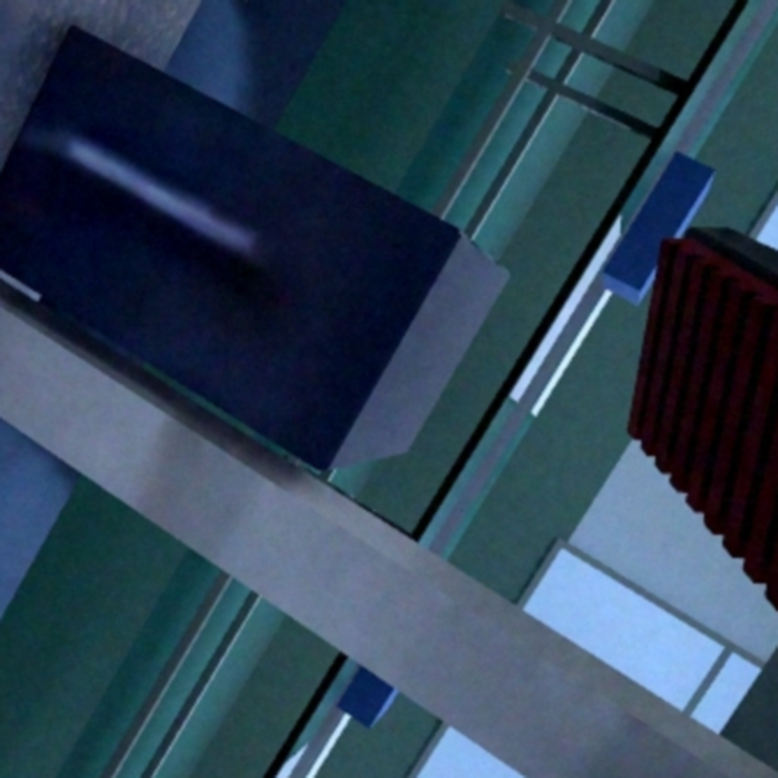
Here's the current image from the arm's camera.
The real width of the dark box located at (140,153) is about 12.7 cm.
Taking its longest dimension, the dark box located at (140,153) measures about 26.6 cm.
The depth of the dark box located at (140,153) is 53.6 cm.
